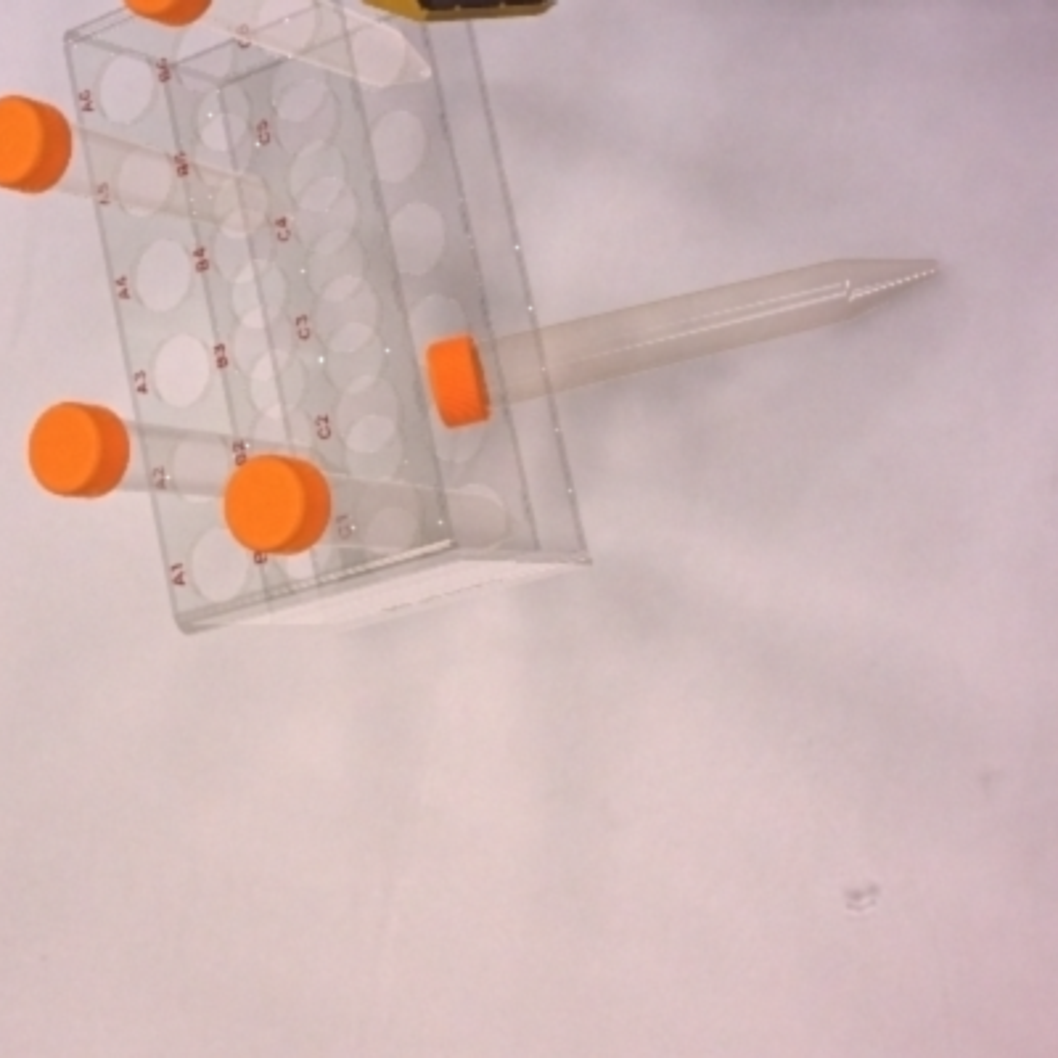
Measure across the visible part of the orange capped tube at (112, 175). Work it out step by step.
Real size ≈ 1.5 cm
Endpoints: (107, 200), (122, 137)
Size in pixels = sqrt((122 - 107)^2 + (200 - 137)^2) = 65 px
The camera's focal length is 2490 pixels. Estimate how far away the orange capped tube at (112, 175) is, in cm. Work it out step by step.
Depth = focal length * real size / size in pixels = 2490 * 1.5 / 65 = 57.5 cm
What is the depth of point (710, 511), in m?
0.604
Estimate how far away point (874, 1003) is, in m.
0.579
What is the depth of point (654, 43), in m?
0.614
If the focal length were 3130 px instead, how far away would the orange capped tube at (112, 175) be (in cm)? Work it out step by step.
Depth = focal length * real size / size in pixels = 3130 * 1.5 / 65 = 72.2 cm
